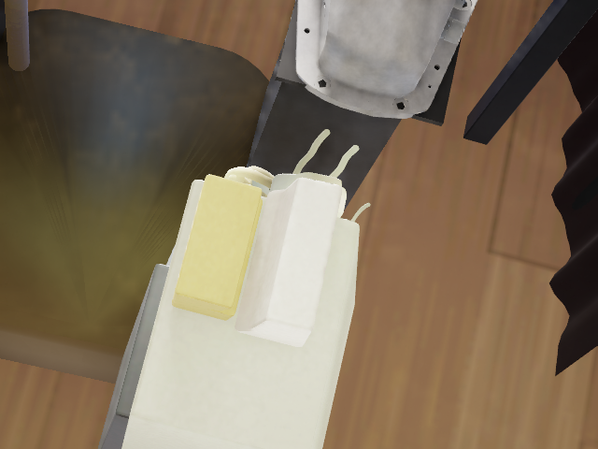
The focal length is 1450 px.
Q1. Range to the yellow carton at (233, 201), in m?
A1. 1.12 m.

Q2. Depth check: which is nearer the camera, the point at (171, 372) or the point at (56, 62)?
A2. The nearer one is the point at (171, 372).

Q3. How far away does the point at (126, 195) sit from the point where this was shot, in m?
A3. 1.89 m.

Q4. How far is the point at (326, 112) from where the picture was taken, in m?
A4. Its depth is about 1.64 m.

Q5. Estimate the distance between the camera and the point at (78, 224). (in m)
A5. Somewhere near 1.87 m.

